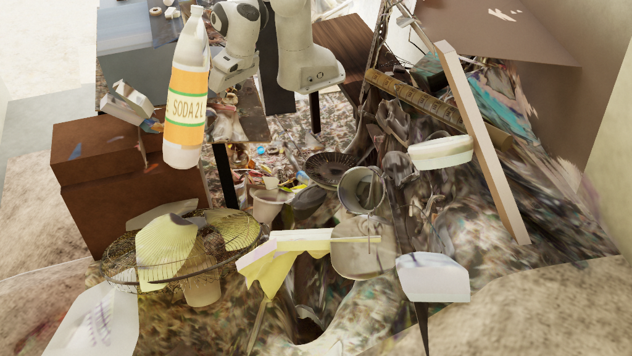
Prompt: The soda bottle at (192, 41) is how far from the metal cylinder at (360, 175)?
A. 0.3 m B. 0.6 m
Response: B.

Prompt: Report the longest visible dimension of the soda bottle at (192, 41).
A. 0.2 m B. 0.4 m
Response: B.

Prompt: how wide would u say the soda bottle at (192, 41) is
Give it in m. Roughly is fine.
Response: 0.1 m.

